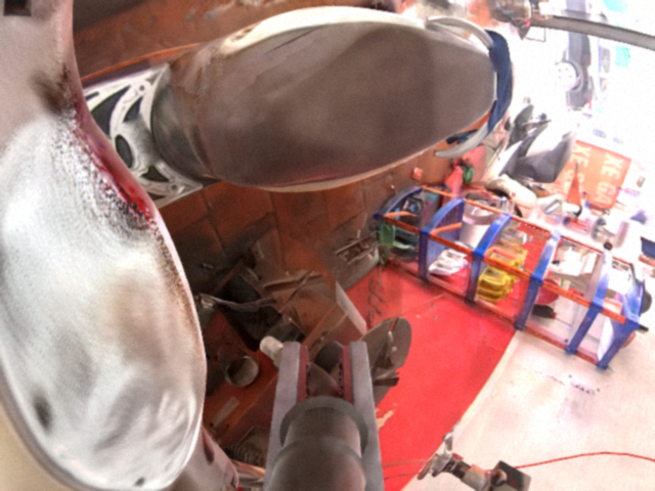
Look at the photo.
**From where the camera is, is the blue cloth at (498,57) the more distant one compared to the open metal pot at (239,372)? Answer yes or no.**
no

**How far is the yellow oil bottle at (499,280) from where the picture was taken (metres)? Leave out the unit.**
1.685

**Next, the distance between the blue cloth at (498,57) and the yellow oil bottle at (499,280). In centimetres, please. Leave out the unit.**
134.3

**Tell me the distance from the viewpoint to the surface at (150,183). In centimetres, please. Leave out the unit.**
77.3

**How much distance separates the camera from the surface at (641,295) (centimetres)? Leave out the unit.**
103.1

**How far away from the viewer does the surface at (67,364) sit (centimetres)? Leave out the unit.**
8.5

